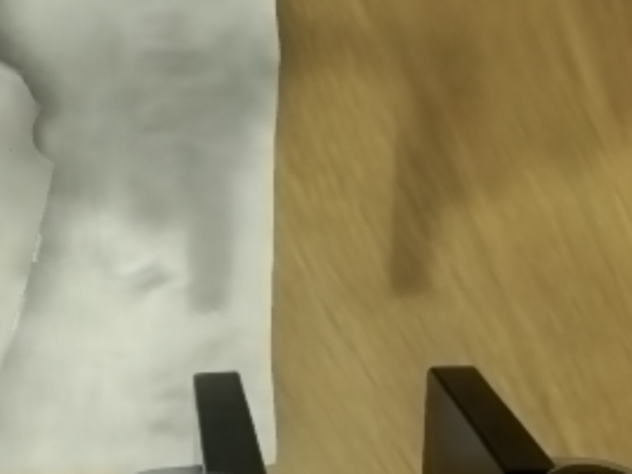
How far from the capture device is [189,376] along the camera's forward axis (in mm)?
200

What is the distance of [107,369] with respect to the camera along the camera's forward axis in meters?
0.197

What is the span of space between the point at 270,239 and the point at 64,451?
0.054 m

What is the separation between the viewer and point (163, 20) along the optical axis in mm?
183

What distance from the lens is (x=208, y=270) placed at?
0.644 feet

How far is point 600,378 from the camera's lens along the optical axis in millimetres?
218

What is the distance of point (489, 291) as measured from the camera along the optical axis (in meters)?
0.209

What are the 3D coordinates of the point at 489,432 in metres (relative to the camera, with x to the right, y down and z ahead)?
(0.022, 0.025, 0.148)

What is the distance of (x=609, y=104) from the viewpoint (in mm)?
204

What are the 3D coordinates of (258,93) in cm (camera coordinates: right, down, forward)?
(-1.0, -2.4, 18.8)

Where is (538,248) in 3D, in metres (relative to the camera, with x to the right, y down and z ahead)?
(0.039, 0.002, 0.208)

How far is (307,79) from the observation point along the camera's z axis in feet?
0.631

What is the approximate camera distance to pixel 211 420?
148 mm

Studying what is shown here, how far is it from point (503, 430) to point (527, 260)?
6.5 cm
